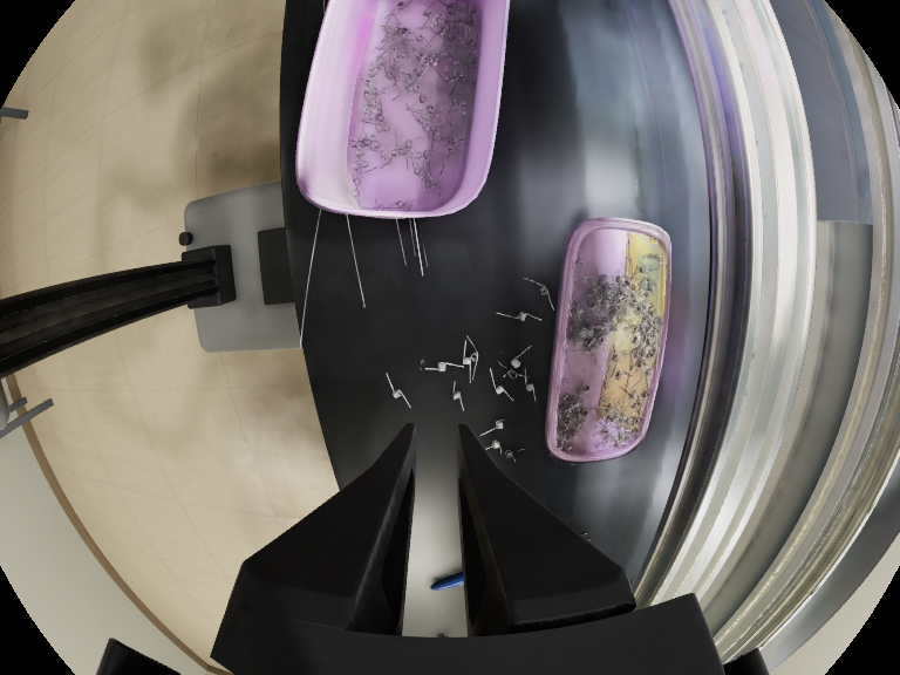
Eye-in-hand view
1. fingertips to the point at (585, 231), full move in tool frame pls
right 7.3 centimetres, up 5.6 centimetres, forward 7.9 centimetres
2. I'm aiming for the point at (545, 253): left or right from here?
right
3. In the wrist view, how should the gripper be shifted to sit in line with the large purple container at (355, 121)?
left 4.1 centimetres, up 11.1 centimetres
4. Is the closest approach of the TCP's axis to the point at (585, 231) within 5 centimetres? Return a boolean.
false
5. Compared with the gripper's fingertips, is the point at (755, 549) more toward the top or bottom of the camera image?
bottom
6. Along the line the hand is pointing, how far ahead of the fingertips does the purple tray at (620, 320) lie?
7.1 centimetres
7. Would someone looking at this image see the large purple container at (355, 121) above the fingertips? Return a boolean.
true
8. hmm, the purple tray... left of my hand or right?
right
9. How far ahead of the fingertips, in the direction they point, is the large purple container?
9.1 centimetres
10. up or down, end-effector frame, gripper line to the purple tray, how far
up 1.1 centimetres
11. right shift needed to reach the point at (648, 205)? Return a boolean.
true
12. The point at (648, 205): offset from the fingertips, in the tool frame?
right 11.7 centimetres, up 7.3 centimetres, forward 9.1 centimetres
